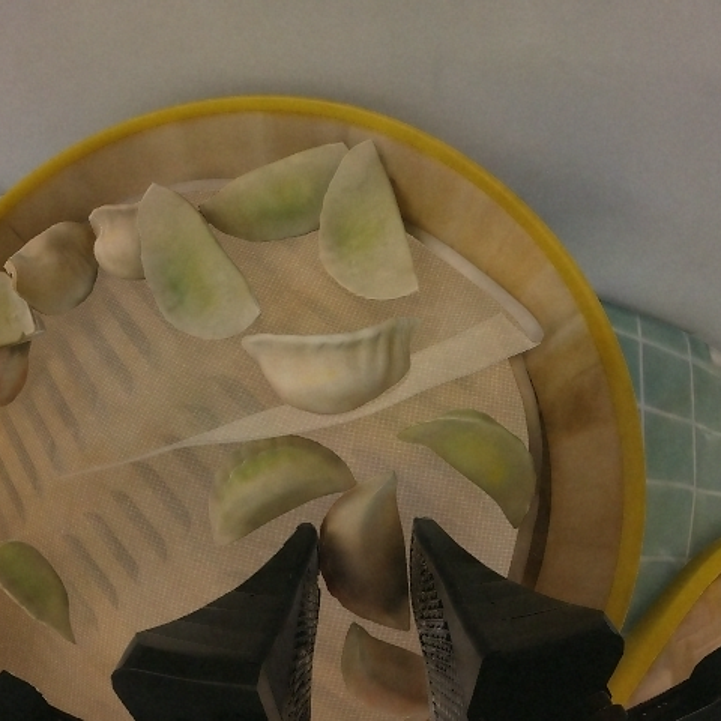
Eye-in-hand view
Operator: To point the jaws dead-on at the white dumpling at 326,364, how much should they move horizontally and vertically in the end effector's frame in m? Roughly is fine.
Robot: left: 0.01 m and up: 0.05 m
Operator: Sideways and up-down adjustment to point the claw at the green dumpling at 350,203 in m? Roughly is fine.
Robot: left: 0.00 m and up: 0.11 m
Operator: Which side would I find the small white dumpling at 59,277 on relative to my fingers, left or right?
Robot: left
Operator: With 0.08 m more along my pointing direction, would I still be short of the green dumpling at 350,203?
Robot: no
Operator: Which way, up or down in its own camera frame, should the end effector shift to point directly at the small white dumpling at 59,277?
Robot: up
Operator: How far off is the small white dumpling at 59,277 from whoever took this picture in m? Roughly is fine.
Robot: around 0.12 m
